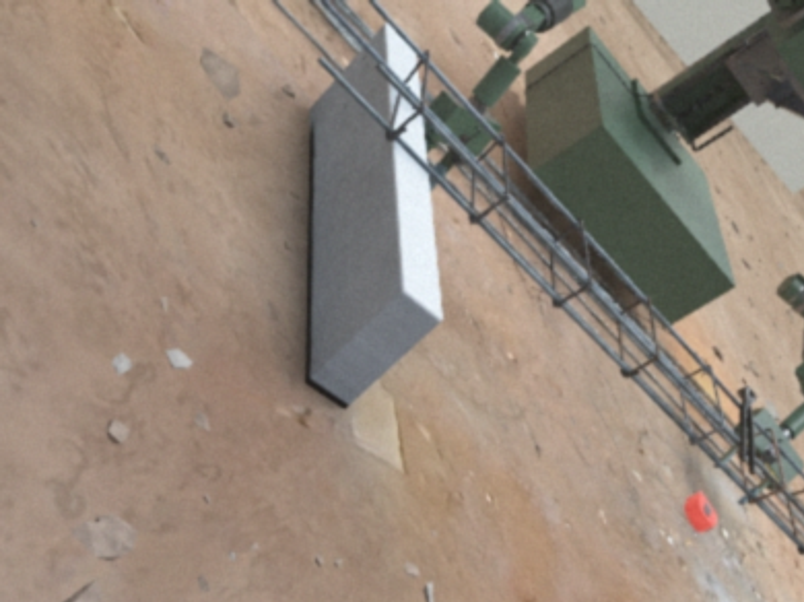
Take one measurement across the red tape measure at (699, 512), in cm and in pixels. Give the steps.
True size: about 7.7 cm
Edge pixels: (689, 497), (710, 529)
Size in pixels = sqrt((710 - 689)^2 + (529 - 497)^2) = 38 px
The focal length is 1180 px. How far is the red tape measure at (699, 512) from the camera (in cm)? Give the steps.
Distance from the camera = focal length * true size / size in pixels = 1180 * 7.7 / 38 = 239.1 cm
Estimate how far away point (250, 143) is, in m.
1.67
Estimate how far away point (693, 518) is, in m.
2.34
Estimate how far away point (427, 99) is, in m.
2.35
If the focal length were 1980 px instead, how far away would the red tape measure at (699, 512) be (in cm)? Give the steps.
Distance from the camera = focal length * true size / size in pixels = 1980 * 7.7 / 38 = 401.2 cm
